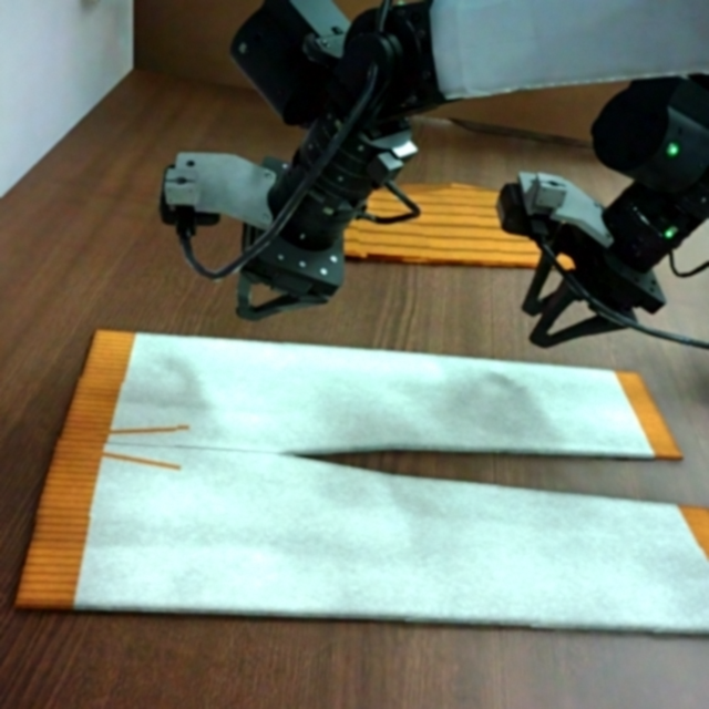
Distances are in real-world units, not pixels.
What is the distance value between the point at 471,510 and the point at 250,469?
0.150m

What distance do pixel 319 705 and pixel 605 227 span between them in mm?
405

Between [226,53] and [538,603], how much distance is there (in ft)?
3.298

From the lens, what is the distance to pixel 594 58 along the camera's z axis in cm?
51.3

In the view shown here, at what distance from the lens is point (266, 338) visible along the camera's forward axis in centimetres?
84.5

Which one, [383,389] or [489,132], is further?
[489,132]

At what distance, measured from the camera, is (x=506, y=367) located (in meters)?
0.846

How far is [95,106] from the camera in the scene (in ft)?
4.172

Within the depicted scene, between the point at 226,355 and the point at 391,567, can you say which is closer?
the point at 391,567

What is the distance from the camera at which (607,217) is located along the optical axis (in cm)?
75.1

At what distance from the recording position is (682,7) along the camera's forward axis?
47.4 centimetres

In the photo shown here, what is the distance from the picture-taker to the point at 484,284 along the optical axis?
3.237 ft

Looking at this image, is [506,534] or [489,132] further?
[489,132]

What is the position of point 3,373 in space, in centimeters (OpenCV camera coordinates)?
(-25.9, 1.4, 75.2)

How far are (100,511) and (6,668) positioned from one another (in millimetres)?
125

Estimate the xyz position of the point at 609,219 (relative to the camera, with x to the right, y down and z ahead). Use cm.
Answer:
(18.8, -9.9, 74.9)

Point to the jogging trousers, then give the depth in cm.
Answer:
(143, 444), 69.3 cm

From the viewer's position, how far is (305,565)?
0.613 m
